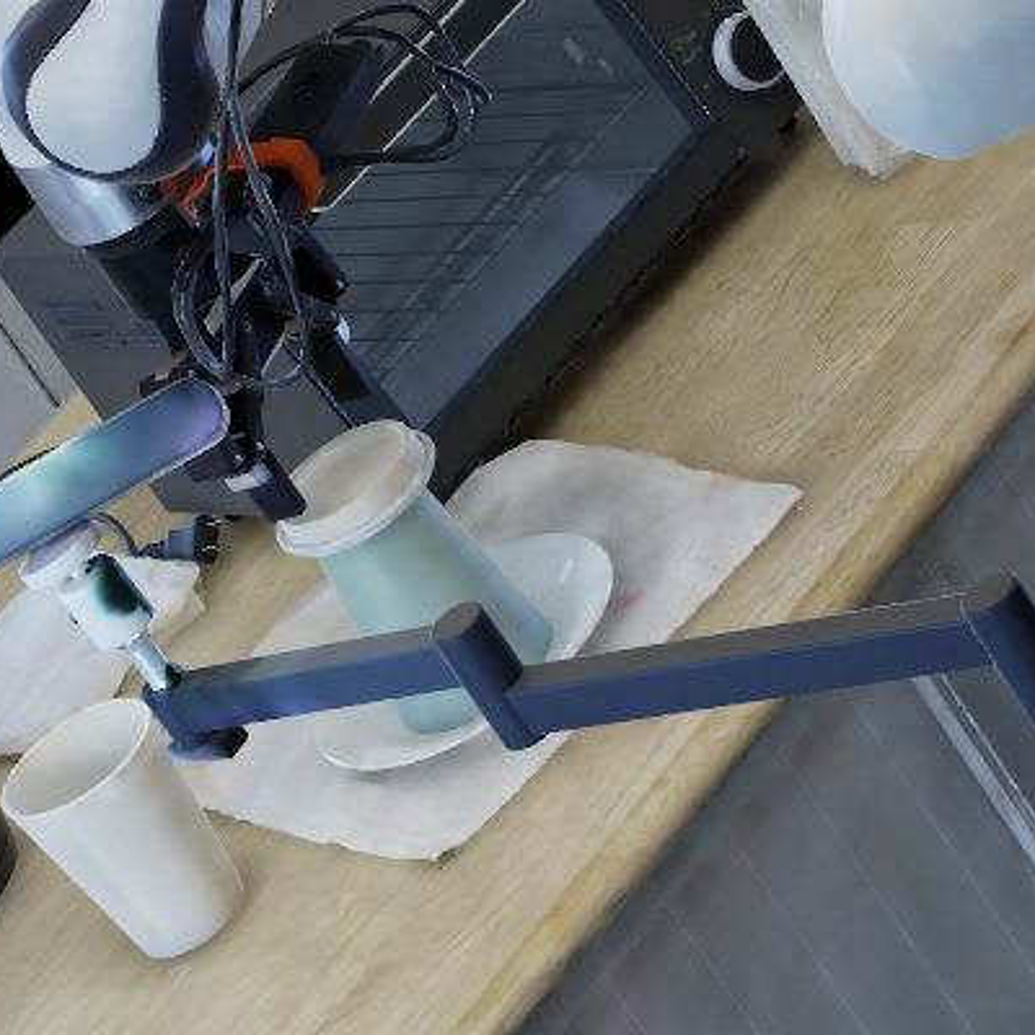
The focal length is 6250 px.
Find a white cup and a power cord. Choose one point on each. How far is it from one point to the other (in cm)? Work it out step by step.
White cup: at (89, 780), depth ≈ 306.4 cm
Power cord: at (205, 549), depth ≈ 336.4 cm
Gap across the image ≈ 12.1 cm
Depth gap = 336.4 − 306.4 = 30.0 cm
Total distance = √(gap across the image² + depth gap²) = √(12.1² + 30.0²) = 32.3 cm
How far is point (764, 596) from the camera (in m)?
3.006
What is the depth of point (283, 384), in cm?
273.7
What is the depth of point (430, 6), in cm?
325.6
